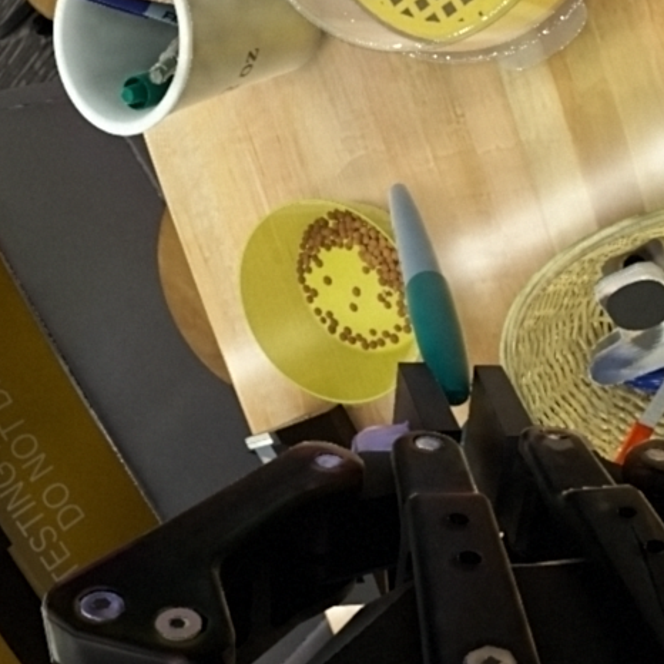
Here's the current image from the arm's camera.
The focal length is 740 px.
Could you estimate how far the point at (436, 516) is from the camera? Report lengths in inches. Round it. Just the number.
4
the pen seen at (406, 238) further from lens than the point at (639, 247)
No.
How far from the pen seen at (406, 238) is the yellow bowl seen at (354, 379)? Report lengths in inches. Round it. Just the number.
9
